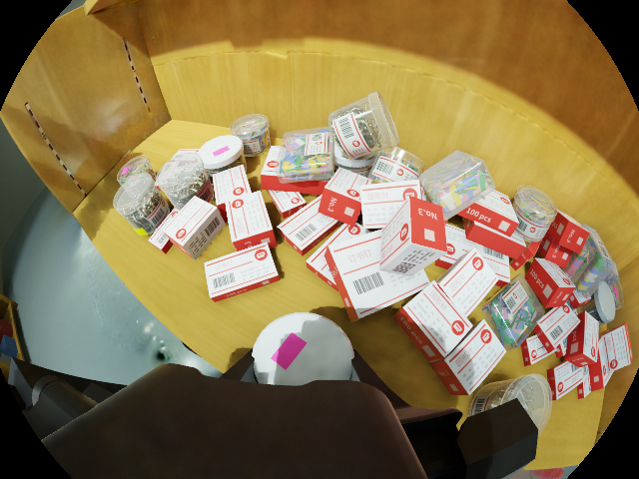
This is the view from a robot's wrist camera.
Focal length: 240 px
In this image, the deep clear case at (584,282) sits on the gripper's right.
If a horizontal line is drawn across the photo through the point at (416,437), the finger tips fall above it.
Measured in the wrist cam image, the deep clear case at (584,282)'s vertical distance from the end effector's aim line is 19 millimetres up.
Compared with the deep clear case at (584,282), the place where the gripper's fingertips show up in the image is lower.
